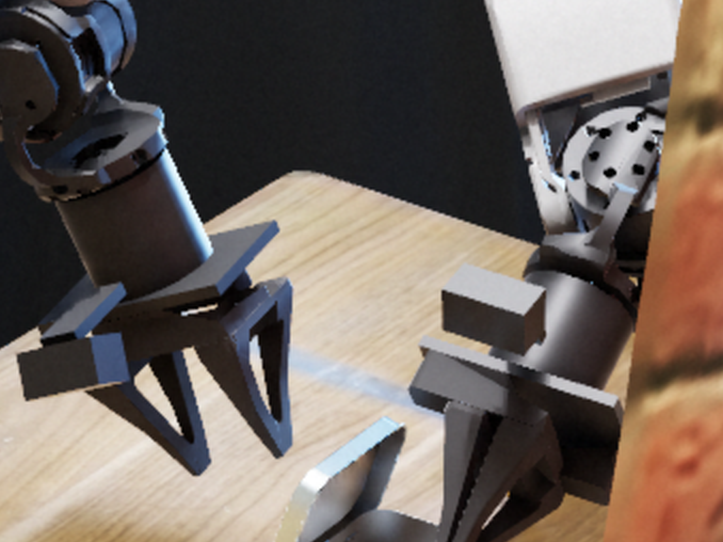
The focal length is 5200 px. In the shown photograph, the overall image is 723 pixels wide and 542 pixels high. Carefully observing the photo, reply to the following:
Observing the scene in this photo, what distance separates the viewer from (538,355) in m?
2.43

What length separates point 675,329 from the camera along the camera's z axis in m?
1.17

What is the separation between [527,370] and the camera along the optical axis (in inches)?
95.46

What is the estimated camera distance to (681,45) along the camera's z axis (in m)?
1.14

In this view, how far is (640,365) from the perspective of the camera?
1.17 meters

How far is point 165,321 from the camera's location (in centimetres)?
237.4

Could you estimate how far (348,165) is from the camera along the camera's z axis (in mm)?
4179

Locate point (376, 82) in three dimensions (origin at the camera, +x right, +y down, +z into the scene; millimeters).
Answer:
(12, -151, 4148)

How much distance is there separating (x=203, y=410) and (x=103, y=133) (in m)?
0.23

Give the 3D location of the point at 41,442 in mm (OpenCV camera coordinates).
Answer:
(-156, 84, 2534)

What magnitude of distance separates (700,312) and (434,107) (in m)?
2.97

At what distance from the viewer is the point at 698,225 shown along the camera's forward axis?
3.837ft

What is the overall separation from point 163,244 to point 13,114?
0.09m

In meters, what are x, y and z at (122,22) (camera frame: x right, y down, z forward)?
(-0.109, -0.113, 2.363)

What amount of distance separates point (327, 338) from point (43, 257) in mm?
1709

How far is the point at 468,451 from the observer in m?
2.41

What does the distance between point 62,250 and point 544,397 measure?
1.94 m
